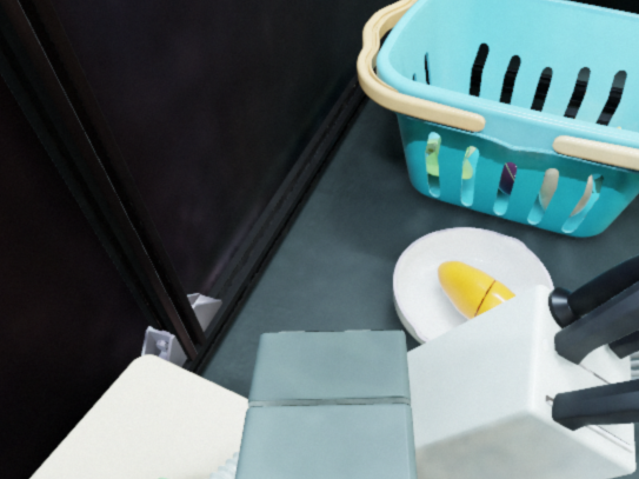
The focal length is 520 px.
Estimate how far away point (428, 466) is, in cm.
27.4
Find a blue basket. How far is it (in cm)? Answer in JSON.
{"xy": [458, 13], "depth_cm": 46.8}
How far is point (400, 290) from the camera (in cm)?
39.8
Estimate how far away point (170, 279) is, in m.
0.301
